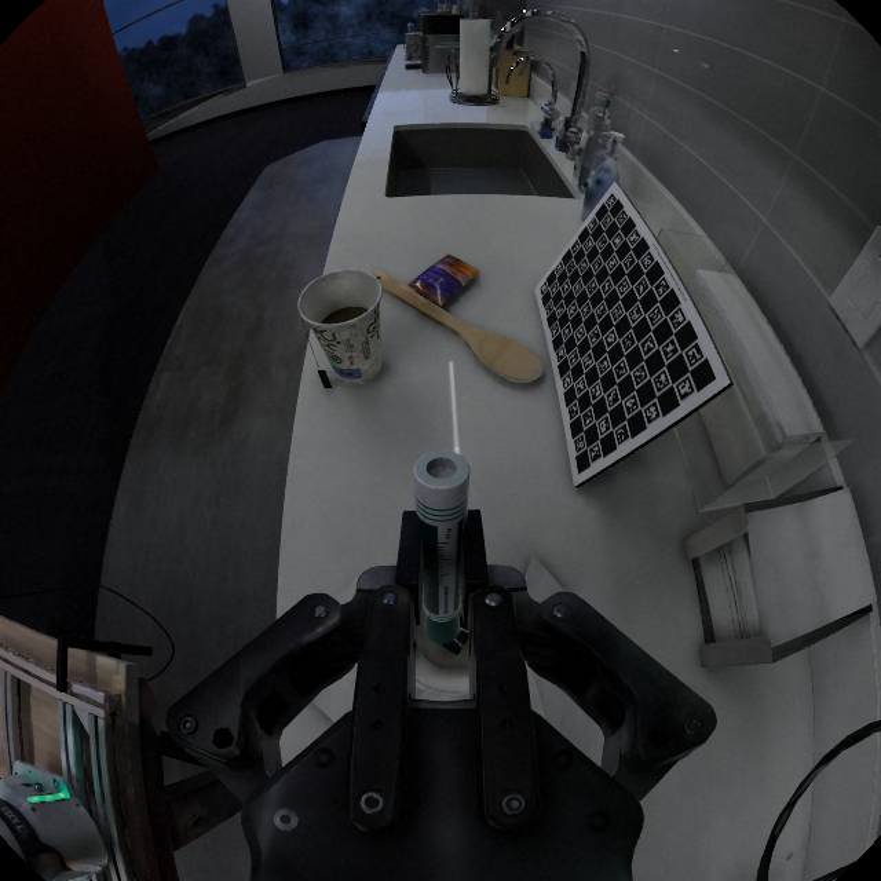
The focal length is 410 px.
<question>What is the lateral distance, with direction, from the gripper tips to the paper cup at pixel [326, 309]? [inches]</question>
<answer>5.2 in left.</answer>
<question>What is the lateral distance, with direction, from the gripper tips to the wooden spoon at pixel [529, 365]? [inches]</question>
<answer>4.2 in right.</answer>
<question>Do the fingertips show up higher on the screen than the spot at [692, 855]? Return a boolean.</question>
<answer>True.</answer>
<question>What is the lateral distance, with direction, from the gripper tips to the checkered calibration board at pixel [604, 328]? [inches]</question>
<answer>6.8 in right.</answer>
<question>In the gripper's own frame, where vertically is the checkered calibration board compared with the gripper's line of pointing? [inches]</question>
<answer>0.8 in up.</answer>
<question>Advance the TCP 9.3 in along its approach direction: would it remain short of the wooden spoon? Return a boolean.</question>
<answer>True</answer>
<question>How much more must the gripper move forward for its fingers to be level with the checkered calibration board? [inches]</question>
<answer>11.3 in.</answer>
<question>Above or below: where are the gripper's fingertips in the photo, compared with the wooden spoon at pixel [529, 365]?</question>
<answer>Below.</answer>
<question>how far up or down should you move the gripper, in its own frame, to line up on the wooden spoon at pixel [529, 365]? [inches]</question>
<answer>1.8 in down.</answer>
